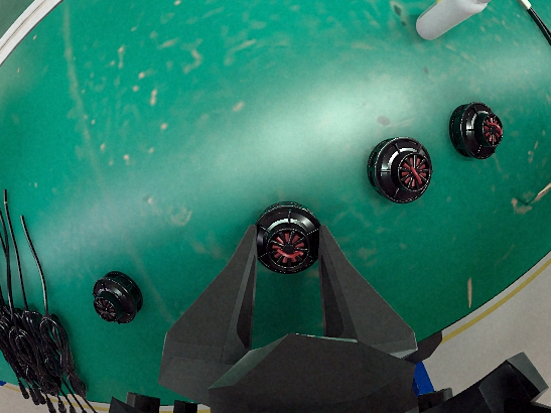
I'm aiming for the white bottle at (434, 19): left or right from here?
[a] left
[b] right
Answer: b
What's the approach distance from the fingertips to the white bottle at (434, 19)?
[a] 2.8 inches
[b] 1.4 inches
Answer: a
